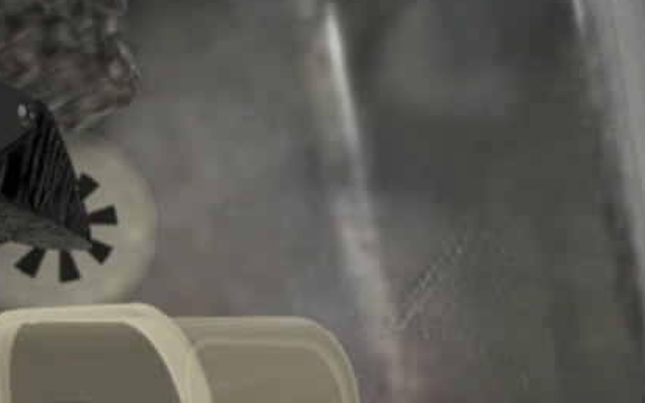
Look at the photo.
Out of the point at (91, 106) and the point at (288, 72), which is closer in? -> The point at (91, 106).
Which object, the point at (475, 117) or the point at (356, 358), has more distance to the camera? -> The point at (356, 358).
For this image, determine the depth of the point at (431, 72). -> 11.9 inches.
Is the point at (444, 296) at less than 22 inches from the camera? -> Yes.
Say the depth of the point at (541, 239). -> 10.6 inches.
